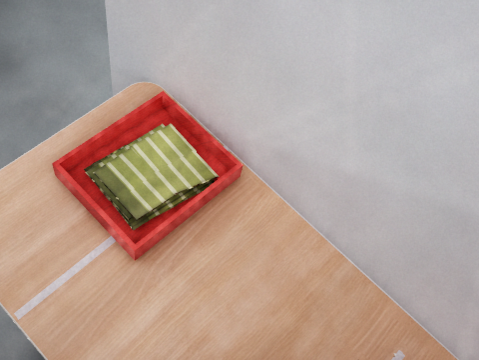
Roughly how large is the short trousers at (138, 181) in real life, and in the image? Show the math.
True size ≈ 17.3 cm
Endpoints: (107, 199), (195, 150)
Apparent size = √((195 - 107)² + (199 - 150)²) = 101 px
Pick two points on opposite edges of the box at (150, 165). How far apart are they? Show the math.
True size ≈ 24.1 cm
Endpoints: (91, 213), (200, 126)
Apparent size = √((200 - 91)² + (213 - 126)²) = 139 px
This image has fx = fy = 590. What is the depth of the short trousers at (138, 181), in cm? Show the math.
Depth = focal length × true size / apparent size = 590 × 17.3 / 101 = 101.1 cm
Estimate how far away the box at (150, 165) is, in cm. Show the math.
Depth = focal length × true size / apparent size = 590 × 24.1 / 139 = 102.3 cm
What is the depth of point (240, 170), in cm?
100.5
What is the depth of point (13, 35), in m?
2.067
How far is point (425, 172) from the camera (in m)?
0.723
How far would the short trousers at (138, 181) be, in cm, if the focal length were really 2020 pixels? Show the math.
Depth = focal length × true size / apparent size = 2020 × 17.3 / 101 = 346.0 cm
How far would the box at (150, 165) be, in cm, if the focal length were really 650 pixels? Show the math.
Depth = focal length × true size / apparent size = 650 × 24.1 / 139 = 112.7 cm
